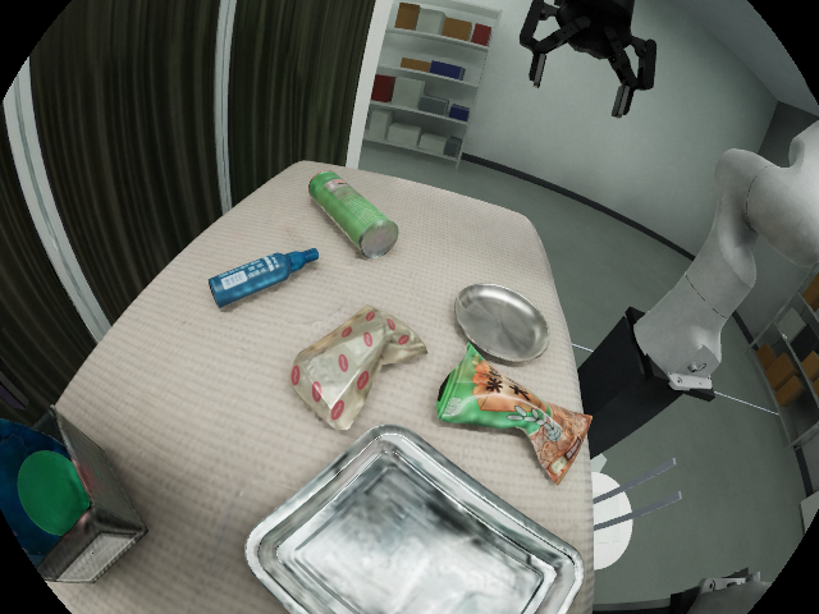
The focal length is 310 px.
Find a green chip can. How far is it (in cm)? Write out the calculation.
Location: (332, 187)
Edge pixels: (330, 217), (357, 191)
Span in pixels = sqrt((357 - 330)**2 + (217 - 191)**2) = 37 px
Real span ~ 6.0 cm
Depth = focal length * real span / span in pixels = 310 * 6.0 / 37 = 50.3 cm
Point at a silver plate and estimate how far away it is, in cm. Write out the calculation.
Location: (520, 329)
Edge pixels: (455, 299), (547, 345)
Span in pixels = sqrt((547 - 455)**2 + (345 - 299)**2) = 103 px
Real span ~ 14.0 cm
Depth = focal length * real span / span in pixels = 310 * 14.0 / 103 = 42.1 cm
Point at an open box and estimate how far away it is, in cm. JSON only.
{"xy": [127, 521], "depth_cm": 12.8}
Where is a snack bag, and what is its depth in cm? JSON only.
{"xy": [472, 380], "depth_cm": 29.9}
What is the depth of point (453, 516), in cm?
23.0
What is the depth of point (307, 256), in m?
0.401
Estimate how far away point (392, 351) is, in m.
0.319
